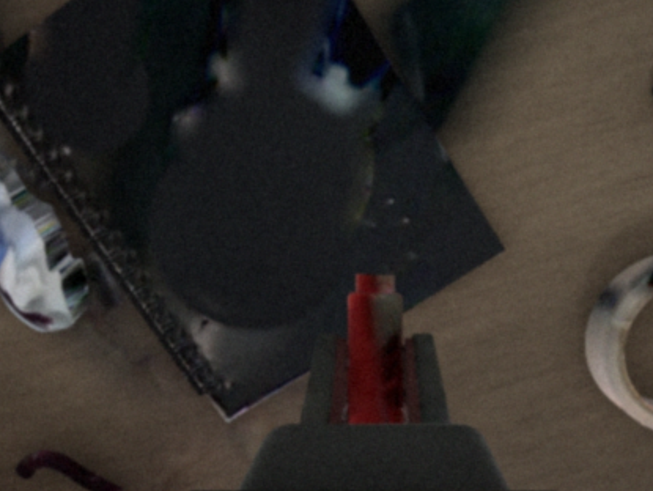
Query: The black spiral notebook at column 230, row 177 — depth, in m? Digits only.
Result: 0.275
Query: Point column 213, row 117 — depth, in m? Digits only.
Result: 0.273
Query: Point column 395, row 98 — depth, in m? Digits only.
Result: 0.261
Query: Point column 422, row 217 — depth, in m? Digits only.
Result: 0.265
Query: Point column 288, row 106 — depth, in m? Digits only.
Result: 0.268
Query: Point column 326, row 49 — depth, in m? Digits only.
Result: 0.263
